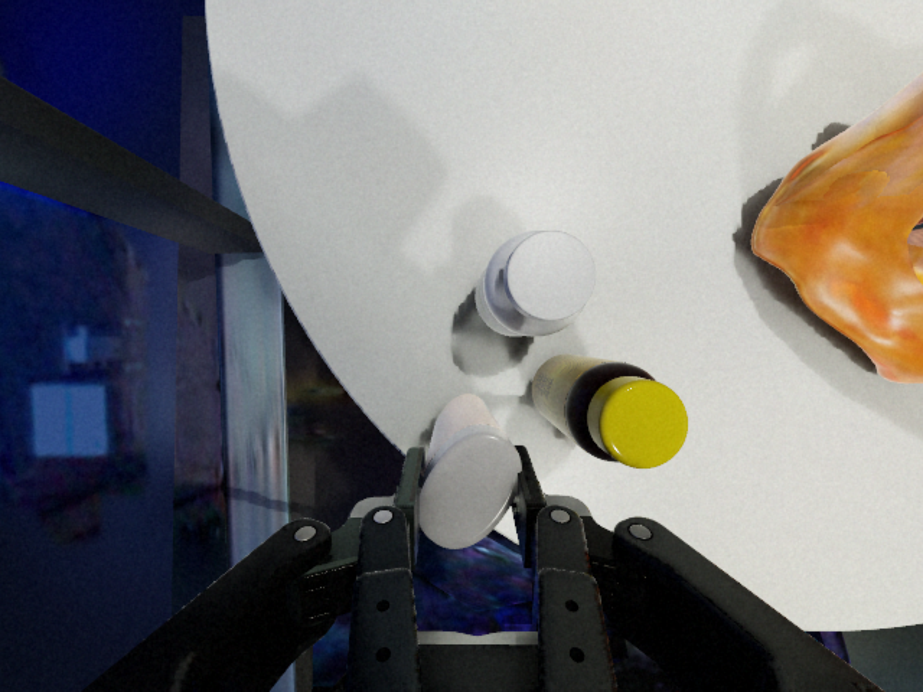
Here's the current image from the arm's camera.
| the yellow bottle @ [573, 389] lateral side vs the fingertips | Right. |
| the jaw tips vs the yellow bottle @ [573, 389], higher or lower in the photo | Lower. |
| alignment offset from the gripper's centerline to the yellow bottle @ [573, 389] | 0.054 m right / 0.015 m up. |
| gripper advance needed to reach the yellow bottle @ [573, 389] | 0.046 m. |
